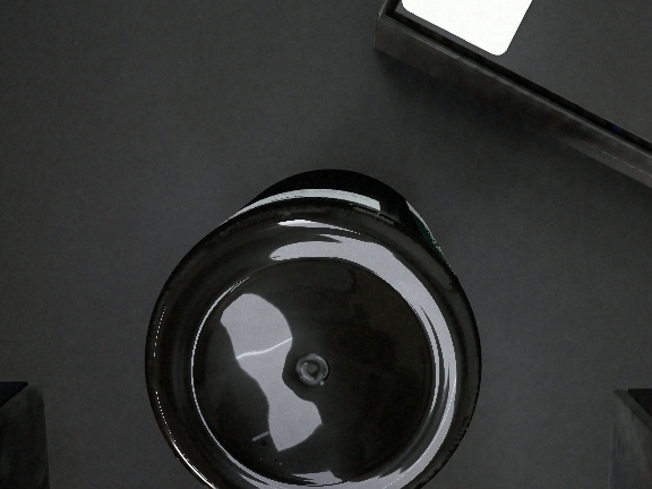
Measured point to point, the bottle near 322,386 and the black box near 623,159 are 0.108 m apart.
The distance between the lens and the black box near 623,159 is 0.198 m.
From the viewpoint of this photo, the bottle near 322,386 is 0.144 m away.
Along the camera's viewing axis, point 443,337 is 0.138 m out.
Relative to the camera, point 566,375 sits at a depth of 0.258 m.
